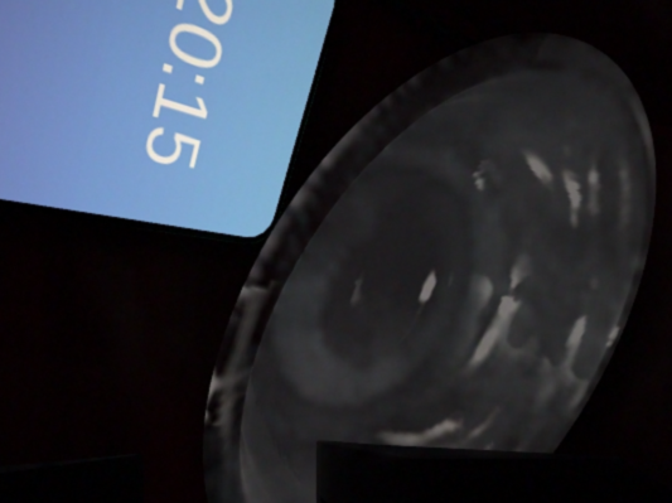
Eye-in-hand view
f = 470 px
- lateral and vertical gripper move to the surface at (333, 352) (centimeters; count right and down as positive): (2.9, -1.3)
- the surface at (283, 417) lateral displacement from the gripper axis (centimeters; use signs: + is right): 1.1
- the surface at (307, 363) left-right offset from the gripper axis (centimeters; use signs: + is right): 1.9
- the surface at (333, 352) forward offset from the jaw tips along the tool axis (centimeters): 6.8
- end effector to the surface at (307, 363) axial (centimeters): 6.4
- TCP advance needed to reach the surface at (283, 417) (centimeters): 6.2
